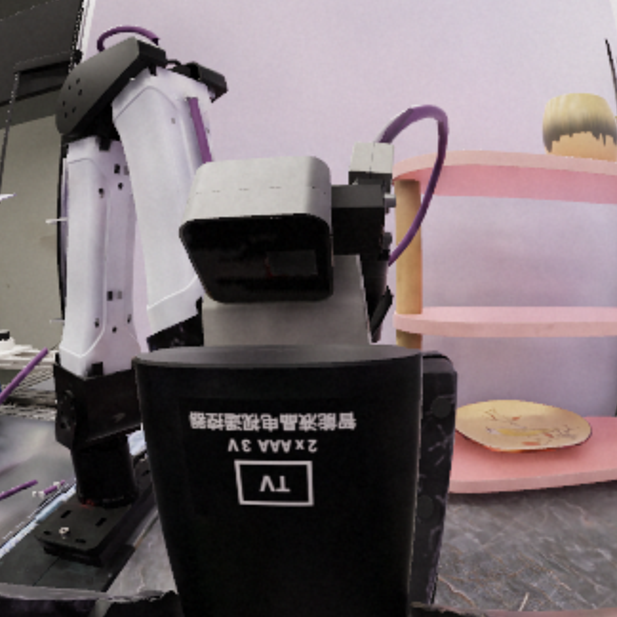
In terms of distance from the camera, by what margin does the beige decorated plate near column 534, row 423 exceed the pink tiered shelf near column 616, row 181? (Unit: centimetres) Reply in plain English.
Answer:
With the pink tiered shelf near column 616, row 181 set to zero depth, the beige decorated plate near column 534, row 423 sits at 14.9 centimeters.
In terms of distance from the camera, by what margin does point column 589, row 115 exceed point column 92, row 389? (Unit: centimetres) Reply in plain English.
Answer:
With point column 92, row 389 set to zero depth, point column 589, row 115 sits at 6.0 centimeters.
In terms of distance from the camera, by what margin does point column 555, row 467 exceed point column 271, row 231? (Unit: centimetres) Reply in plain English.
Answer:
With point column 271, row 231 set to zero depth, point column 555, row 467 sits at 29.5 centimeters.
